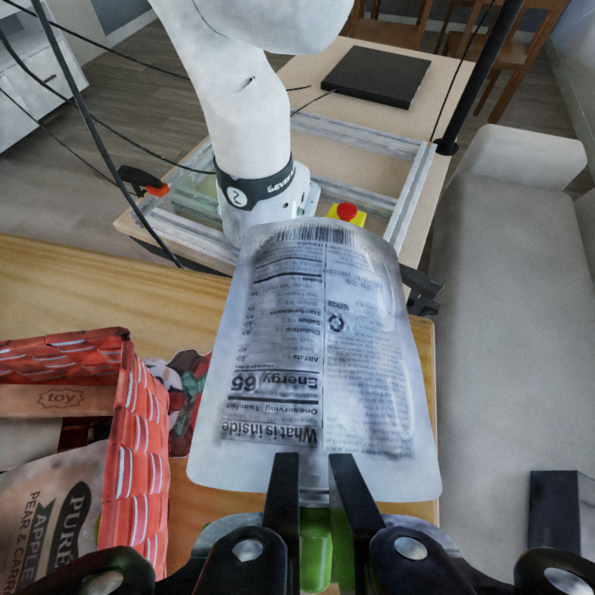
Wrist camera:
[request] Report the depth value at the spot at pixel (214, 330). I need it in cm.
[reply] 23.6 centimeters.
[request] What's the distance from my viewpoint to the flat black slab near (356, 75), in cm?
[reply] 91.4 centimeters.
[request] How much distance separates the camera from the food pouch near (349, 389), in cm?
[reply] 9.7 centimeters.
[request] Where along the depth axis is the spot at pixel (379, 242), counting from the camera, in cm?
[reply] 13.8 centimeters.
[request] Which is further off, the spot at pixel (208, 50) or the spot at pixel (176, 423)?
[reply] The spot at pixel (208, 50).
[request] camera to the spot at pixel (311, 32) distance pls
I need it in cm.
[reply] 24.0 centimeters.
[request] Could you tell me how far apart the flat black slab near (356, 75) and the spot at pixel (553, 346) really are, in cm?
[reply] 102.2 centimeters.
